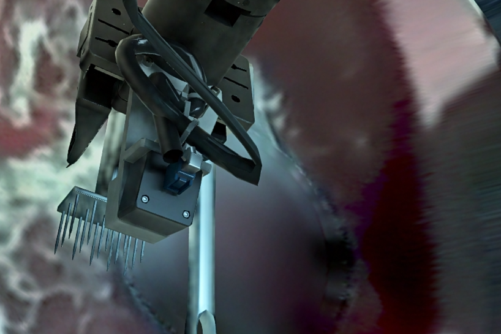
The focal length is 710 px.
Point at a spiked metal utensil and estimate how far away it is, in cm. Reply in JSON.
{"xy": [81, 201], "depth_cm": 42.9}
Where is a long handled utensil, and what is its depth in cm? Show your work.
Location: (198, 289)
Endpoints: (188, 275), (214, 275)
Size in the image = 214 − 188 = 26 px
Physical size ≈ 1.7 cm
Depth = focal length × physical size ÷ size in the image = 710 × 1.7 ÷ 26 = 46.4 cm
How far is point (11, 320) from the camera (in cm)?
39.5
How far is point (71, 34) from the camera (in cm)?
49.2
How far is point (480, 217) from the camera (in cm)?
50.1
